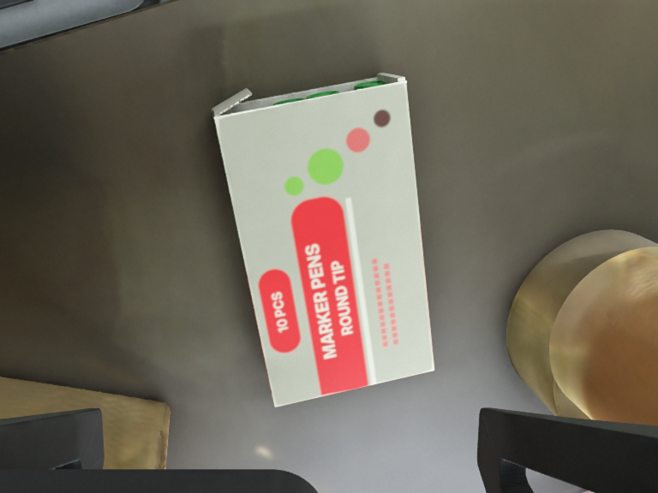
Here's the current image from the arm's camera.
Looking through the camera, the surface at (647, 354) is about 23.3 cm away.
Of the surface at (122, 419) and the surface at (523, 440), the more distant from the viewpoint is the surface at (122, 419).
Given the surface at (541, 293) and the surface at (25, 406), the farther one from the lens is the surface at (541, 293).
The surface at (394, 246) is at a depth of 27.0 cm.
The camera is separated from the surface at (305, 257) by 26.3 cm.
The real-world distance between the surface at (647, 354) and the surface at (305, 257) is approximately 13.6 cm.
